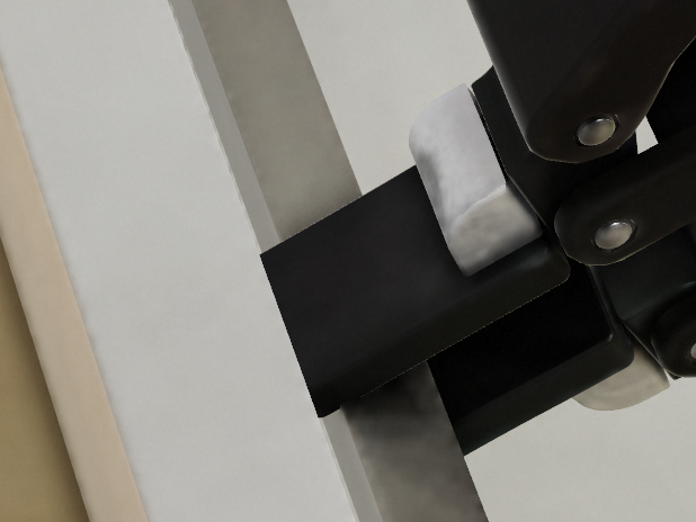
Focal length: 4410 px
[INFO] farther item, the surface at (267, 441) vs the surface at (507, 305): The surface at (507, 305)
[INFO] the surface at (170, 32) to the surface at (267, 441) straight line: 5.6 centimetres
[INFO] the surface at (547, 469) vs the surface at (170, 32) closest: The surface at (170, 32)
